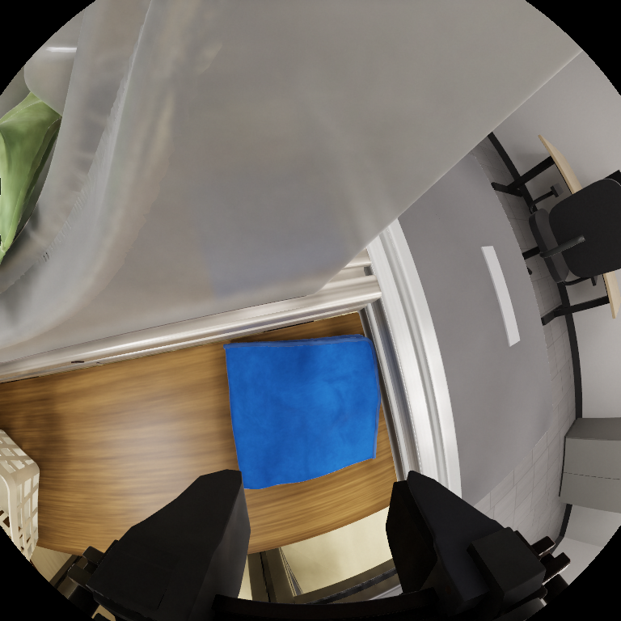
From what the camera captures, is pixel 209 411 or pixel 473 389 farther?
pixel 473 389

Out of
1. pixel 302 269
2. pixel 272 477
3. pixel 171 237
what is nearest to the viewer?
pixel 171 237

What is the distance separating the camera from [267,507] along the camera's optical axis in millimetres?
151

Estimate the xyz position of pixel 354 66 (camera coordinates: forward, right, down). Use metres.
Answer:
(0.021, 0.005, -0.030)

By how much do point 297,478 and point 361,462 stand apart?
56 mm

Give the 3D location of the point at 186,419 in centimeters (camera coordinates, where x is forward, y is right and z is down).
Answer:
(15.2, -8.4, 7.4)

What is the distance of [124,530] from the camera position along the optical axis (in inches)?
4.47

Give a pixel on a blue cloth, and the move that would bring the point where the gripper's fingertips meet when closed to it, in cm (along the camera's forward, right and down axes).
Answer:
(330, 384), offset (11.1, 1.2, -0.2)

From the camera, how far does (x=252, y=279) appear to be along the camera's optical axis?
0.096 meters

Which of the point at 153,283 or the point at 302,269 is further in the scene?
the point at 302,269

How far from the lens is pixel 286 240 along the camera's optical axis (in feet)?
0.230

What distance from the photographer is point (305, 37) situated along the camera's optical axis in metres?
0.017

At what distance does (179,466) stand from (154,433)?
2.9 cm

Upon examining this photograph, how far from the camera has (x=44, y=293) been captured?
64 mm

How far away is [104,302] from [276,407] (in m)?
0.122

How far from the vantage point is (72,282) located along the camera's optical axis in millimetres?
56

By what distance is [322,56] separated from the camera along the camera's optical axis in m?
0.019

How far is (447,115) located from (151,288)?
0.090 metres
